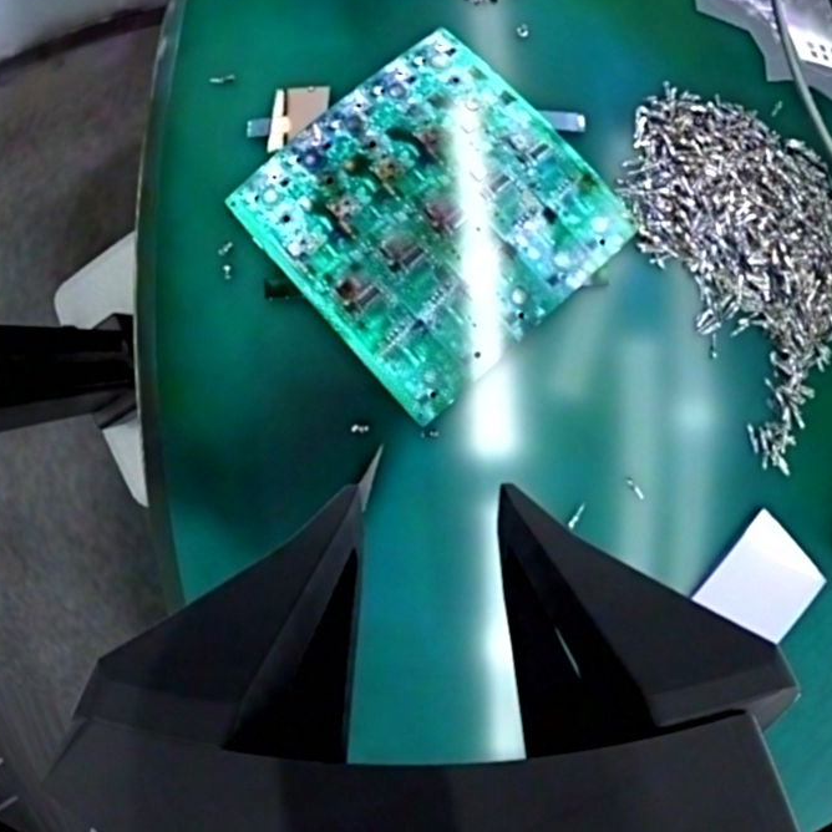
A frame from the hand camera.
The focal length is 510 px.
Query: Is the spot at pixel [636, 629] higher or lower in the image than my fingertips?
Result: Lower
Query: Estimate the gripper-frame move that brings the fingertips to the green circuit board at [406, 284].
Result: Left: 0.8 cm, up: 1.4 cm, forward: 13.5 cm
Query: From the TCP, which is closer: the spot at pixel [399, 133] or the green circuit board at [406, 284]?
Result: The green circuit board at [406, 284]
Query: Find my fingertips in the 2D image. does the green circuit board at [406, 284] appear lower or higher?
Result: Higher
